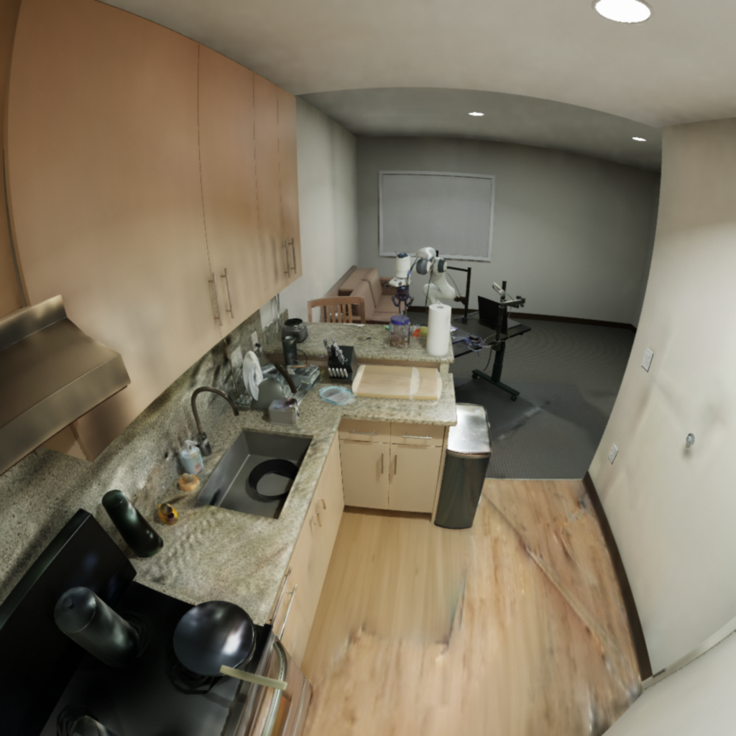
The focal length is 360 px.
Prompt: distance camera the wooden chair near (338, 299)
Tell me briefly.
Response: The wooden chair near (338, 299) sits about 9.7 feet away.

Prompt: Estimate depth: the paper towel roll near (444, 311). Tell me briefly.
Response: Estimated at 6.5 feet.

Prompt: Looking at this photo, what's the depth of the spot at pixel (177, 546)? Tell me briefly.
Response: I'd say 3.5 feet.

Prompt: Can you tell if the trash can near (462, 509) is closer to the camera than the spot at pixel (126, 84)?
Response: no

Prompt: Depth estimate for the wooden cutting board near (429, 388), please. Tell me briefly.
Response: 6.4 feet from the camera.

Prompt: What depth would a depth sensor at the camera report for the spot at pixel (552, 491)? Tell me briefly.
Response: Close to 7.6 feet.

Prompt: What distance separates the spot at pixel (405, 543) from the camera? Tell me briefly.
Response: I'd estimate 6.6 feet.

